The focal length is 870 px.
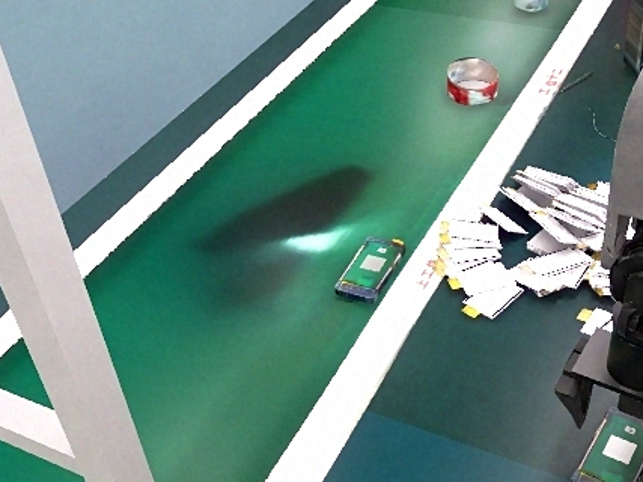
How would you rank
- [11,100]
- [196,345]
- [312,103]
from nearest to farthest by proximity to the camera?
[11,100], [196,345], [312,103]

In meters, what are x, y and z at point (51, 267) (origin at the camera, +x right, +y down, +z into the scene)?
(-0.145, 0.014, 0.470)

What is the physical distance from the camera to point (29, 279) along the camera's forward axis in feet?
1.51

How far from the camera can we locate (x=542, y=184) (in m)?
1.19

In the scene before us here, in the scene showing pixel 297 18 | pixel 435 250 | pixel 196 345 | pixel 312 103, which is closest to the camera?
pixel 196 345

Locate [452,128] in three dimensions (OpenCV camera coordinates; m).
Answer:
(0.208, -0.179, 1.377)

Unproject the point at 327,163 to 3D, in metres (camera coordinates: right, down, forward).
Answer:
(0.009, -0.119, 1.332)

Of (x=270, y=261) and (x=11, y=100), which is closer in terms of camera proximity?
(x=11, y=100)

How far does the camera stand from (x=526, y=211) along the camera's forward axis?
119.5 cm

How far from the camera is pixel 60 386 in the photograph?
0.52m

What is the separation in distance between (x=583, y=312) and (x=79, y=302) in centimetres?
70.1

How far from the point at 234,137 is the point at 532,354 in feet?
2.12

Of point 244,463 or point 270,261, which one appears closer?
point 244,463

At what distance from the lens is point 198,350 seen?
104.5 cm

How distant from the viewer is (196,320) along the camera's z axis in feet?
3.56

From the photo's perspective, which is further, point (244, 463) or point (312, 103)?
point (312, 103)

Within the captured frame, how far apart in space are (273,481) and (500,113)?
763 millimetres

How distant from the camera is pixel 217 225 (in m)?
1.24

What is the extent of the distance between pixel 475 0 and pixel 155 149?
2.447 feet

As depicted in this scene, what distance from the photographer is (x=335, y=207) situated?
1.24 metres

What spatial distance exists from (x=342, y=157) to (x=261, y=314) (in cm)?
35.6

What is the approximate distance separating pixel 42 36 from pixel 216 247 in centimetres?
50.5

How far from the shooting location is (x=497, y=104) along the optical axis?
1.42m
